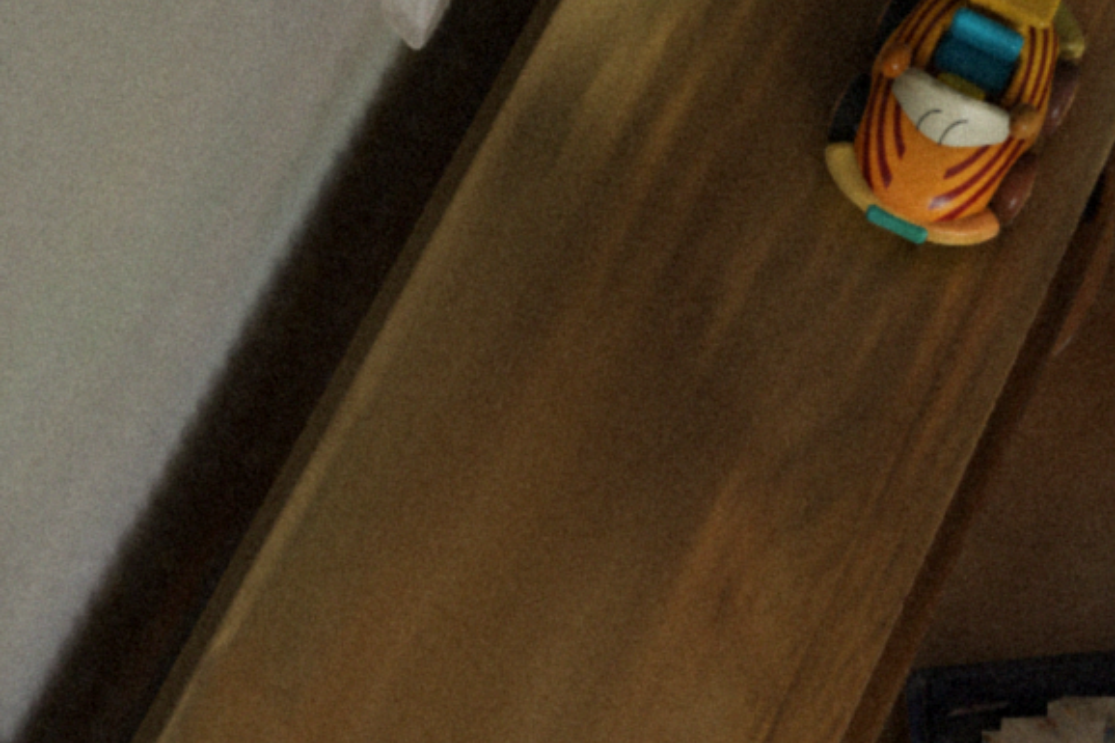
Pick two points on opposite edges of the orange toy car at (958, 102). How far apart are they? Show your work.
True size ≈ 7.2 cm
Edge pixels: (876, 61), (1033, 140)
Apparent size = √((1033 - 876)² + (140 - 61)²) = 176 px
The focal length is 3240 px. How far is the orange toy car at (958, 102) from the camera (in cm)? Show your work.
Depth = focal length · true size / apparent size = 3240 · 7.2 / 176 = 132.5 cm
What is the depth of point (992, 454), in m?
1.351
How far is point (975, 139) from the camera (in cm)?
127.8
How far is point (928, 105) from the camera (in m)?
1.272
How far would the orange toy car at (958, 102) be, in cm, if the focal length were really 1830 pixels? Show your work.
Depth = focal length · true size / apparent size = 1830 · 7.2 / 176 = 74.9 cm
